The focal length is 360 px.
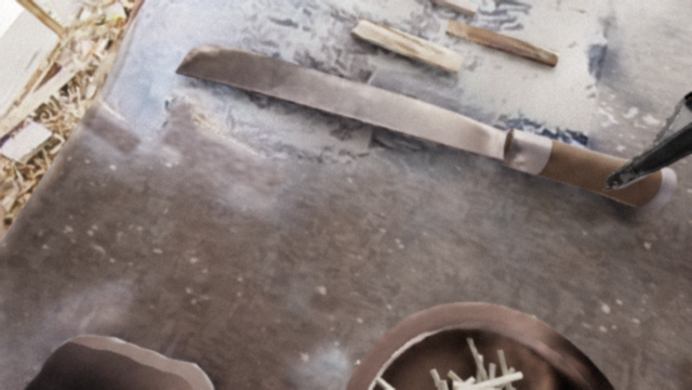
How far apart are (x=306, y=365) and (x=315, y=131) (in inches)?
7.50

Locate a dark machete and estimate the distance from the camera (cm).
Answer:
[423, 126], 31.2 cm

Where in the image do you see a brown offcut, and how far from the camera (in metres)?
[537, 54], 0.357 metres

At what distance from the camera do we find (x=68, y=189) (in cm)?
29.9

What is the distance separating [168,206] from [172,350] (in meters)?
0.111

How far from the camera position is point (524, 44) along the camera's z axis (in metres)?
0.359

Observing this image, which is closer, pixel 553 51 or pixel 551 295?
pixel 551 295

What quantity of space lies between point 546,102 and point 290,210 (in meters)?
0.264

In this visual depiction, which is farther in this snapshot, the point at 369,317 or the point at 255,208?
the point at 255,208

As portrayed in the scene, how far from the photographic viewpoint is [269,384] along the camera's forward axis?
0.834 feet

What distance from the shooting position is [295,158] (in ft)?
1.026

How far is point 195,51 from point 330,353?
0.295 meters

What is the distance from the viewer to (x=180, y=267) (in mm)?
280

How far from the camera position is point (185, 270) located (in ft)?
0.916

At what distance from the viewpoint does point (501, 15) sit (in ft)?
1.252

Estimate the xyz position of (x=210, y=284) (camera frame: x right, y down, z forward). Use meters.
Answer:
(-0.104, 0.069, 0.276)

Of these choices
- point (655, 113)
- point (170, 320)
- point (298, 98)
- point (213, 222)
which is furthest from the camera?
point (655, 113)

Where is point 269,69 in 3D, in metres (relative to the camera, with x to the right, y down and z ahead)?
(-0.071, -0.116, 0.334)

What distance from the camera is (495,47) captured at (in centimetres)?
36.1
